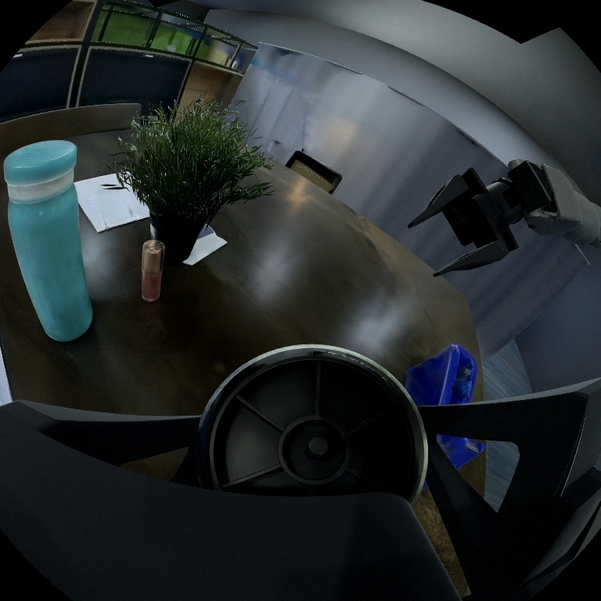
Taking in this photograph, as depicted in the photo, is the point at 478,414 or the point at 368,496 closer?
the point at 368,496

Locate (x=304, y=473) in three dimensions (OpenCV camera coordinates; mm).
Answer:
(2, 61, 78)

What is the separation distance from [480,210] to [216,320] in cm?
34.0

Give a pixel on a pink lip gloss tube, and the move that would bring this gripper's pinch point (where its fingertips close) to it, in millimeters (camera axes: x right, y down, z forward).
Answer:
[152, 287], offset (-184, -68, 185)

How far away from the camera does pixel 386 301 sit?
0.56 m

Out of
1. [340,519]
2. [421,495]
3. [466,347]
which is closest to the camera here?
[340,519]

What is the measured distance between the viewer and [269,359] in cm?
10.0

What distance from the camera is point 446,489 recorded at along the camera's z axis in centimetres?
5.9

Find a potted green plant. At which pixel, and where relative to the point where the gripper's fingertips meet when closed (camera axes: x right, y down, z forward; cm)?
[173,222], offset (-16.7, -15.1, 19.9)

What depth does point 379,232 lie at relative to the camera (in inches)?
34.96

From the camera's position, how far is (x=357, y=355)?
9.9cm

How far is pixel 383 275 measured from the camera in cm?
64.4

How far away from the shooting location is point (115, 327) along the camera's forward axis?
0.25m

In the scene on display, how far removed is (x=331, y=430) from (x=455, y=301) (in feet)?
2.87

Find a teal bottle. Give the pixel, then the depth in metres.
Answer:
(59, 306), 0.170 metres

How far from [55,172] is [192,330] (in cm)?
23.3

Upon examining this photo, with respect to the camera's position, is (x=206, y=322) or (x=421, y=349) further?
(x=421, y=349)

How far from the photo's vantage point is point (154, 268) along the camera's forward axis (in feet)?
0.85

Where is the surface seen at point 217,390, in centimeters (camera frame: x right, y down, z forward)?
(-3.0, 3.3, 8.6)

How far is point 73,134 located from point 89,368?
4.455 feet
